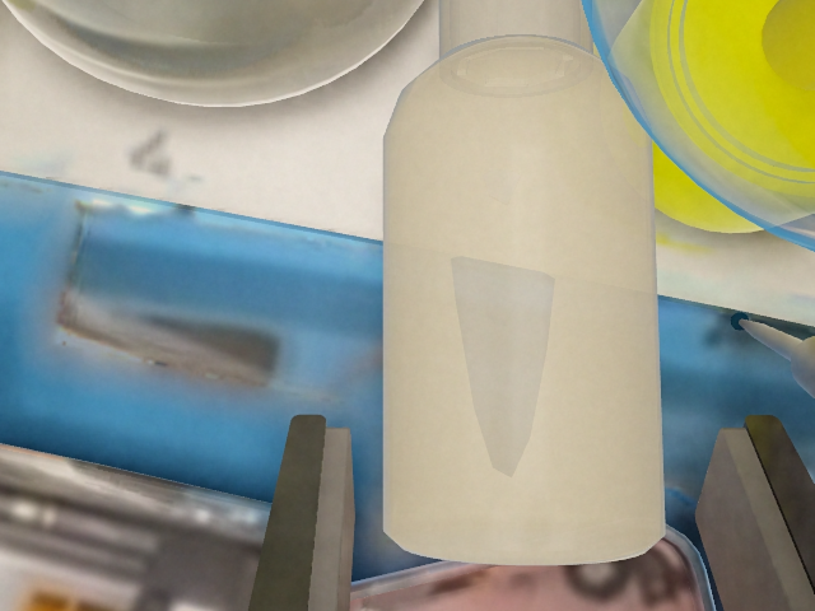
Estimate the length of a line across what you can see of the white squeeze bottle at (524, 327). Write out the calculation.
Physical size ≈ 6.3 cm
Edge pixels: (524, 34), (524, 564)
Size in pixels = 564 - 34 = 530 px
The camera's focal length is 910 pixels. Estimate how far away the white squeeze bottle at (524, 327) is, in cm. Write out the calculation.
Depth = focal length × physical size / size in pixels = 910 × 6.3 / 530 = 10.8 cm
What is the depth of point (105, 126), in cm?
14.3
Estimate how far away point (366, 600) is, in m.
0.13
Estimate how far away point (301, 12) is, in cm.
11.4
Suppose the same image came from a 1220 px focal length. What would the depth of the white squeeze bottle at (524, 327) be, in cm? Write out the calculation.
Depth = focal length × physical size / size in pixels = 1220 × 6.3 / 530 = 14.5 cm
